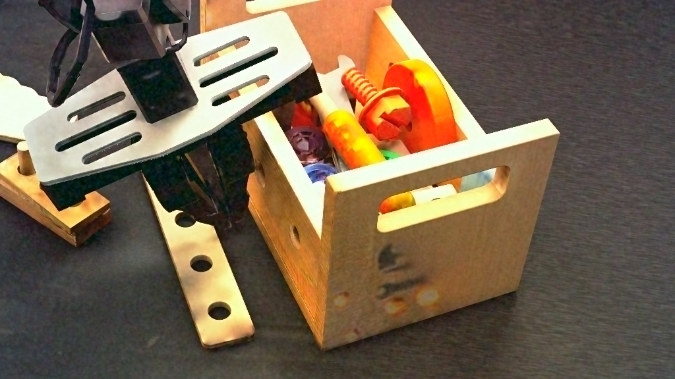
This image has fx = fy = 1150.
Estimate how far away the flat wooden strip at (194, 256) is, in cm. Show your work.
Physical size ≈ 3.0 cm
Edge pixels: (174, 264), (221, 247)
Apparent size = √((221 - 174)² + (264 - 247)²) = 50 px
Depth = focal length × physical size / apparent size = 1150 × 3.0 / 50 = 69.0 cm
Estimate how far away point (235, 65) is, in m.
0.594
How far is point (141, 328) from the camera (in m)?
0.645
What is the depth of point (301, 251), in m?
0.636
